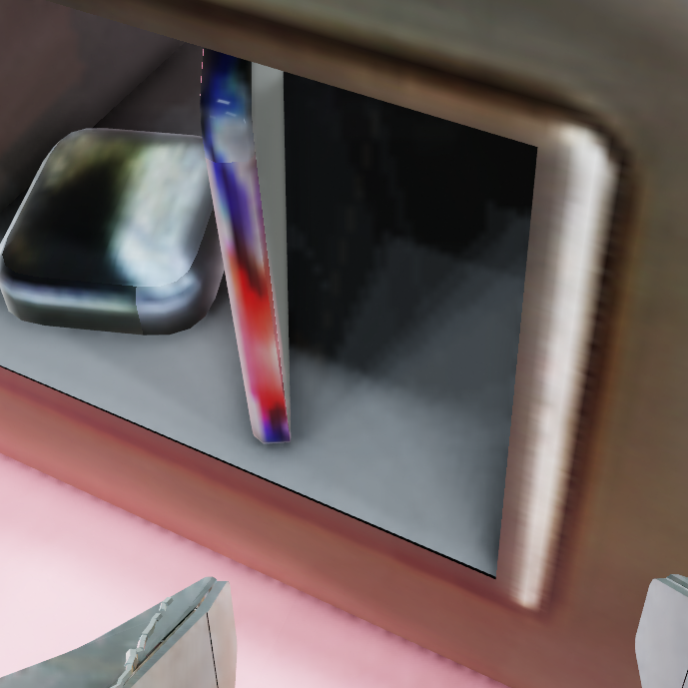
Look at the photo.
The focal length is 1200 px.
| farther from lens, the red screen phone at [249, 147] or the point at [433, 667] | the point at [433, 667] |
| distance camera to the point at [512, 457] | 17 centimetres |
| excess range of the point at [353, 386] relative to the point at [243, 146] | 6 centimetres |
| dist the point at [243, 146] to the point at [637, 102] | 6 centimetres |
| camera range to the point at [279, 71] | 28 centimetres |
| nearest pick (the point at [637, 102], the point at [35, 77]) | the point at [637, 102] |
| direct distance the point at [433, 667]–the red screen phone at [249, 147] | 11 centimetres |
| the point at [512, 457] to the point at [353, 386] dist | 6 centimetres |
